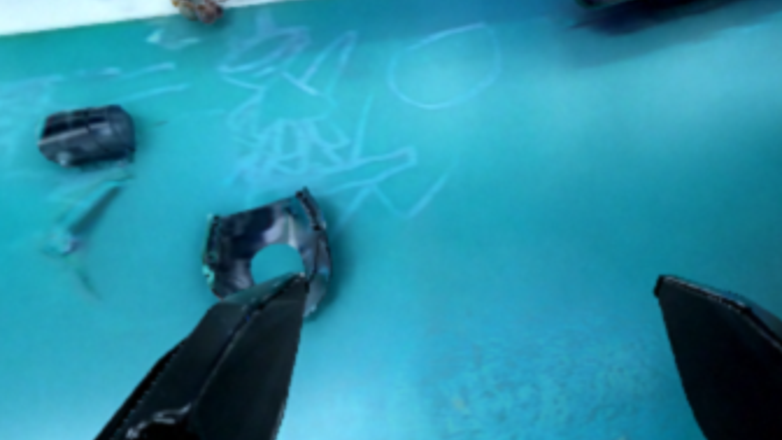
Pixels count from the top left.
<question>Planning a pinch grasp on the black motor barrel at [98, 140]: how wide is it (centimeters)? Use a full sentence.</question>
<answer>The real-world width of the black motor barrel at [98, 140] is close to 2.7cm.</answer>
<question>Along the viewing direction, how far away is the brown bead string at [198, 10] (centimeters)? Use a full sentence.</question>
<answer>In camera coordinates, the brown bead string at [198, 10] has a depth of 24.0cm.</answer>
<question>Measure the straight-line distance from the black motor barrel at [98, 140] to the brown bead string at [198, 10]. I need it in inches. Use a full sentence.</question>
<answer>A string stretched from the black motor barrel at [98, 140] to the brown bead string at [198, 10] would measure 3.6in.</answer>
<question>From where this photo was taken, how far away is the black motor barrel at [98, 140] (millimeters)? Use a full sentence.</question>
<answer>The black motor barrel at [98, 140] is at a depth of 210mm.</answer>
